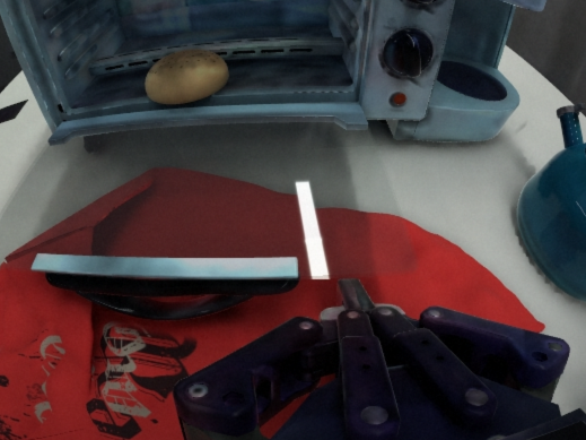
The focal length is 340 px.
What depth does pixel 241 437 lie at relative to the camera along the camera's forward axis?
0.07m

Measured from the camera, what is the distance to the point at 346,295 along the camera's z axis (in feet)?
0.47

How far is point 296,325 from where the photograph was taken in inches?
4.48

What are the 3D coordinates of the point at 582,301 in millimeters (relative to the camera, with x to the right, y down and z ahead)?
(215, 62, 180)

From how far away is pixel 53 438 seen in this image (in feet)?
0.38

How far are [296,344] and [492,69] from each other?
0.36 meters

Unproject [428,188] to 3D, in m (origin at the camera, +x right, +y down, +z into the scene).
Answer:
(0.106, -0.024, 0.247)

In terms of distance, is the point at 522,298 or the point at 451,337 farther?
the point at 522,298

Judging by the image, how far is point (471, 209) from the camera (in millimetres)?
233

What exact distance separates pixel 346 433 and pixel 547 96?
1.715ft

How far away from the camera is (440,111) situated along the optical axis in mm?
243

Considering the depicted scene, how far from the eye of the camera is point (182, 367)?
15.8cm

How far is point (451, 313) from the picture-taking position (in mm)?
113

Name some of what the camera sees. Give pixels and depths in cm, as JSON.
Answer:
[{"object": "teal kettle", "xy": [559, 216], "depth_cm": 17.6}, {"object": "golden-brown rounded toy", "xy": [183, 74], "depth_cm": 21.4}]

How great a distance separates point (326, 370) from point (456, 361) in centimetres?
5.0

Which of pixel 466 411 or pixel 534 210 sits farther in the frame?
pixel 534 210

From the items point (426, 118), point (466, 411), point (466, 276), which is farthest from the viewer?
point (426, 118)

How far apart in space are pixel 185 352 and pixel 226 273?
0.06 metres
